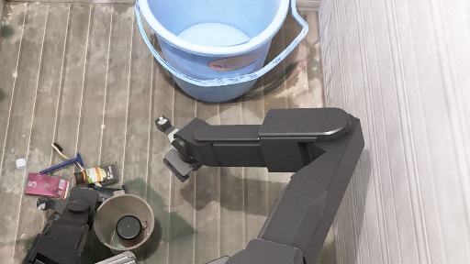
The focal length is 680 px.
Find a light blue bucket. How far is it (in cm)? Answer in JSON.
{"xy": [197, 31], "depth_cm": 202.5}
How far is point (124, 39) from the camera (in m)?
2.001
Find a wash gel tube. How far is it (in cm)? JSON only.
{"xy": [106, 173], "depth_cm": 178.5}
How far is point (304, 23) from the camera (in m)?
1.749
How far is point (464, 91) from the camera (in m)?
0.915
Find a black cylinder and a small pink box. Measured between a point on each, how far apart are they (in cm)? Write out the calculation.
Black cylinder: pixel (124, 228), depth: about 166.3 cm
Small pink box: pixel (53, 183), depth: about 177.4 cm
Difference in the image plane: about 22.8 cm
Depth difference = 177.4 - 166.3 = 11.1 cm
Distance = sqrt(difference in the image plane^2 + depth difference^2) = sqrt(22.8^2 + 11.1^2) = 25.4 cm
